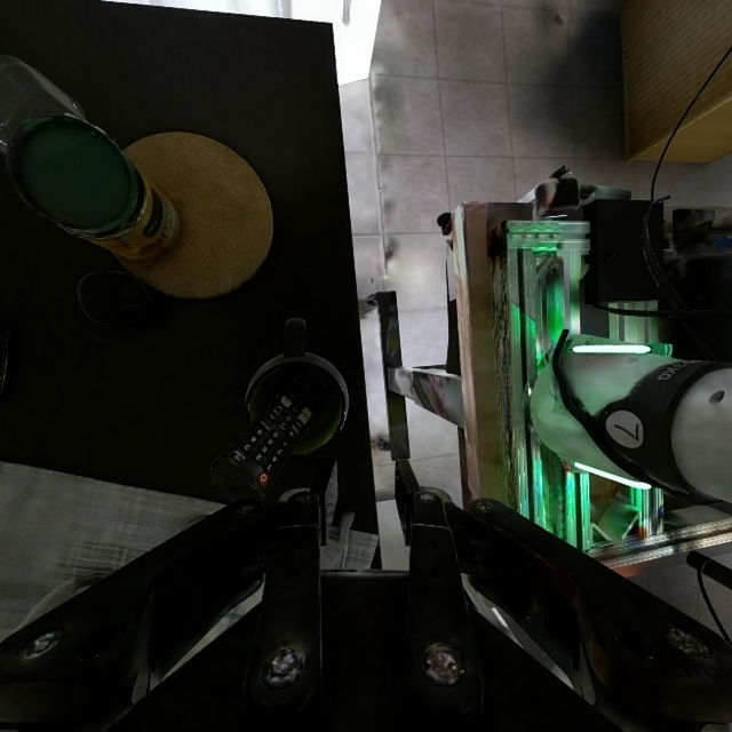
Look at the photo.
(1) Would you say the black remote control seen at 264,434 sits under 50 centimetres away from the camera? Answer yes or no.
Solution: yes
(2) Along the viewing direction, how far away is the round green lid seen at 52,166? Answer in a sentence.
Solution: That's 23.5 centimetres.
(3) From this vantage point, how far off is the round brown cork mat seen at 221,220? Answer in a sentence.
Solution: The depth is 32.2 centimetres.
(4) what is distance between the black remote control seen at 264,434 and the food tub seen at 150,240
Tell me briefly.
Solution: Approximately 23.5 centimetres.
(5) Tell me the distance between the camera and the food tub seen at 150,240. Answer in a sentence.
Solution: The camera is 28.2 centimetres from the food tub seen at 150,240.
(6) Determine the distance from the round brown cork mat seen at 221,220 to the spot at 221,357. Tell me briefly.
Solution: Somewhere around 16.0 centimetres.
